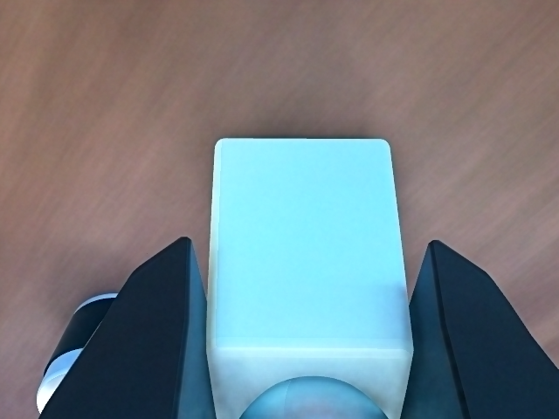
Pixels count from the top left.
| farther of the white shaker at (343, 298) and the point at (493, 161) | point at (493, 161) |
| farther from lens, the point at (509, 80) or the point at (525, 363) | point at (509, 80) |
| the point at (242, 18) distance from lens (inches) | 5 |
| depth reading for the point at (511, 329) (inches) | 3 |
